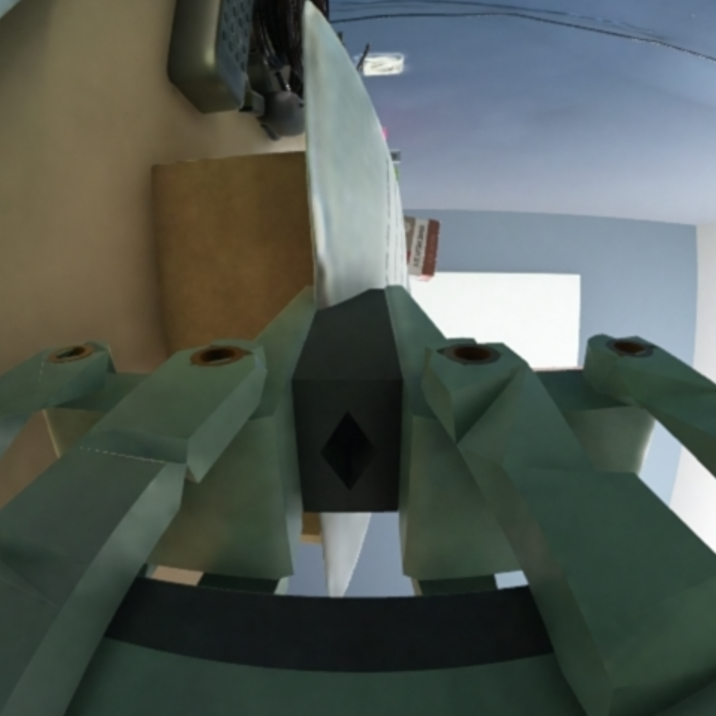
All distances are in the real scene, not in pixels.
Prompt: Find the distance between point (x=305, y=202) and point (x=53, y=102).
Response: 3.4 inches.

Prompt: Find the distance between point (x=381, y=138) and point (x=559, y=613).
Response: 4.0 inches.

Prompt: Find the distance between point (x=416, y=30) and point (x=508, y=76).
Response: 10.0 inches.

